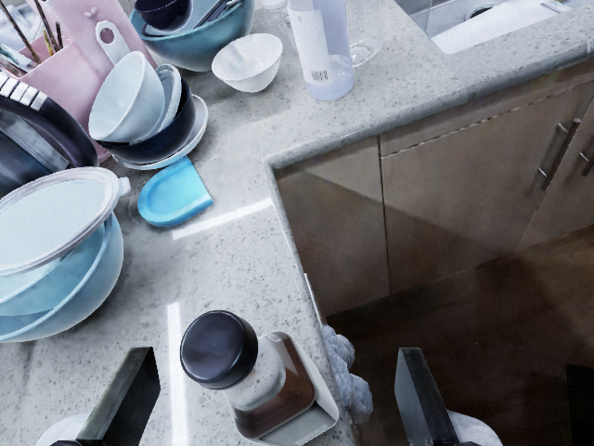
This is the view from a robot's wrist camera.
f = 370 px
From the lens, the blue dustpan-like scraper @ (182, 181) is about 59.2 cm away.
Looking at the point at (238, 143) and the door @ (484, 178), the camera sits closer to the point at (238, 143).
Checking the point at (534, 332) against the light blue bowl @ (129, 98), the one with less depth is the light blue bowl @ (129, 98).
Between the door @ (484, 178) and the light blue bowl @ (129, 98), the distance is 72.3 cm.
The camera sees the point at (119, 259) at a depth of 46.2 cm.
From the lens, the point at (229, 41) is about 68.9 cm away.
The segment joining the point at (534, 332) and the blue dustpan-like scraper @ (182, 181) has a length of 112.8 cm.
